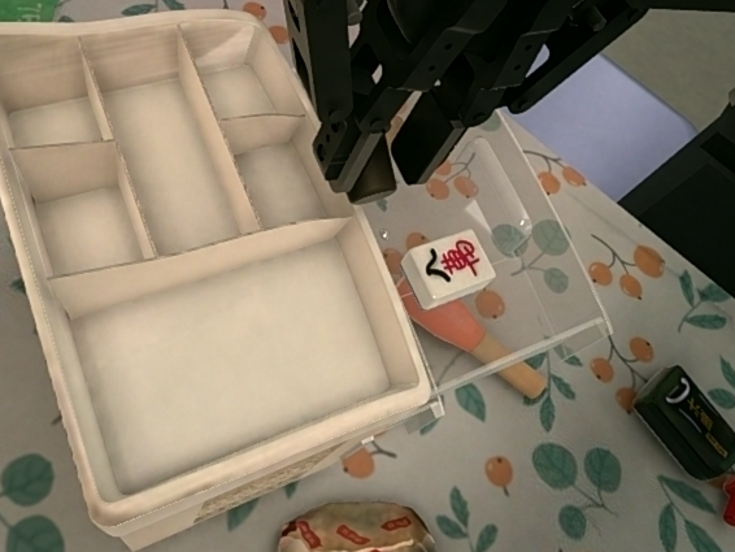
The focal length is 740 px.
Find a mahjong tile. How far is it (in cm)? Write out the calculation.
Location: (464, 261)
Endpoints: (409, 283), (485, 254)
Span in pixels = √((485 - 409)² + (283 - 254)²) = 81 px
Actual span ≈ 4.6 cm
Distance from the camera = focal length · actual span / span in pixels = 740 · 4.6 / 81 = 42.0 cm
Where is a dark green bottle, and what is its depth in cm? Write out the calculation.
Location: (679, 433)
Endpoints: (663, 445), (712, 404)
Span in pixels = √((712 - 663)² + (445 - 404)²) = 64 px
Actual span ≈ 4.7 cm
Distance from the camera = focal length · actual span / span in pixels = 740 · 4.7 / 64 = 54.3 cm
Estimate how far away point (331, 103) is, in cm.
23.0
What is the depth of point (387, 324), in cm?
32.7
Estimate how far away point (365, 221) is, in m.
0.337
